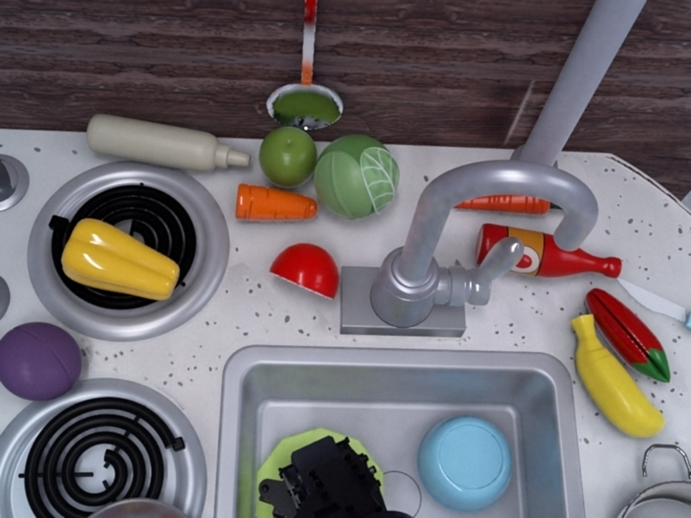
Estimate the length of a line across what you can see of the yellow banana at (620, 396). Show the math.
Real span ≈ 9.6 cm
Edge pixels: (571, 326), (648, 436)
Span in the image = sqrt((648 - 571)^2 + (436 - 326)^2) = 134 px
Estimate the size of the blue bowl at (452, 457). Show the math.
Real span ≈ 7.4 cm
Edge pixels: (464, 415), (464, 512)
Span in the image = 512 - 415 = 97 px
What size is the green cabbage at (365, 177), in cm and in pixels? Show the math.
Real span ≈ 6.5 cm
Edge pixels: (313, 177), (399, 177)
Span in the image = 399 - 313 = 86 px
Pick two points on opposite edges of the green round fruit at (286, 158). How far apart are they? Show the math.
Real span ≈ 4.8 cm
Edge pixels: (279, 186), (296, 127)
Span in the image = sqrt((296 - 279)^2 + (186 - 127)^2) = 61 px
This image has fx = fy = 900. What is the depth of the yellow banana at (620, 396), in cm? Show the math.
Depth = focal length * real span / span in the image = 900 * 9.6 / 134 = 64.5 cm
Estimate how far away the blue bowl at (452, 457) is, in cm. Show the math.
Depth = focal length * real span / span in the image = 900 * 7.4 / 97 = 68.7 cm
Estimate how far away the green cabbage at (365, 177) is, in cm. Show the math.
Depth = focal length * real span / span in the image = 900 * 6.5 / 86 = 68.0 cm
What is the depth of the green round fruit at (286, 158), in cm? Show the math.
Depth = focal length * real span / span in the image = 900 * 4.8 / 61 = 70.8 cm
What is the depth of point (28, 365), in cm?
59.9
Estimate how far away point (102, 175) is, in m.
0.708
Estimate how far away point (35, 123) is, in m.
0.725
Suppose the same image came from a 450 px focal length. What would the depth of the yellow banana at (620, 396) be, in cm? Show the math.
Depth = focal length * real span / span in the image = 450 * 9.6 / 134 = 32.2 cm
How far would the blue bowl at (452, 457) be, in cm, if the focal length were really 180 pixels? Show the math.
Depth = focal length * real span / span in the image = 180 * 7.4 / 97 = 13.7 cm
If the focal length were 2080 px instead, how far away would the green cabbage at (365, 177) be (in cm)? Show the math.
Depth = focal length * real span / span in the image = 2080 * 6.5 / 86 = 157.2 cm
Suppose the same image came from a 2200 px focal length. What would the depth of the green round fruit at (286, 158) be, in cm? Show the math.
Depth = focal length * real span / span in the image = 2200 * 4.8 / 61 = 173.1 cm
